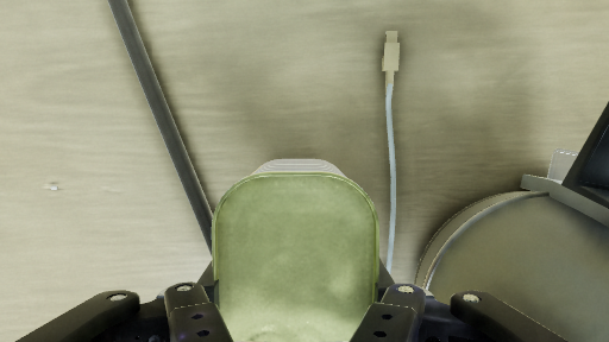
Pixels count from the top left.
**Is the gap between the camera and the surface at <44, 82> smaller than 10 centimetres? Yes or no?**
No.

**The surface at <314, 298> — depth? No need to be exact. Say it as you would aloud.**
Fourteen centimetres.

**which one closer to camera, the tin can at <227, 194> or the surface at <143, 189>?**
The tin can at <227, 194>.

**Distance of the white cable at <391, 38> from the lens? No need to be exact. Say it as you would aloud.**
Twenty-four centimetres.

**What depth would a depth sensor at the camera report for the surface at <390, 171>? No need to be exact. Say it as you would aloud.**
Twenty-five centimetres.

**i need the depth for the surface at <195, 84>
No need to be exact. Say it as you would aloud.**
Twenty-five centimetres.

